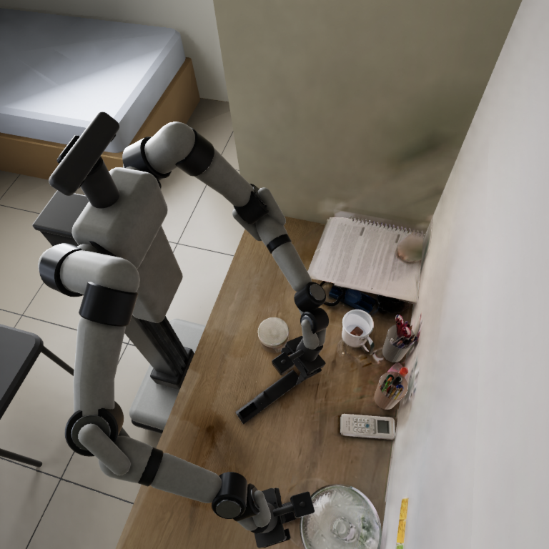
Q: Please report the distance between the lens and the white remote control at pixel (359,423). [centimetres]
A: 113 cm
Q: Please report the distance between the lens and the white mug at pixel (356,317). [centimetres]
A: 125 cm
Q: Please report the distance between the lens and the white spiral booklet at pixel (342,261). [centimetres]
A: 131 cm
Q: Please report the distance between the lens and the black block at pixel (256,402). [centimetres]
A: 118 cm
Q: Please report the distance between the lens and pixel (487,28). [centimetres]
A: 86 cm
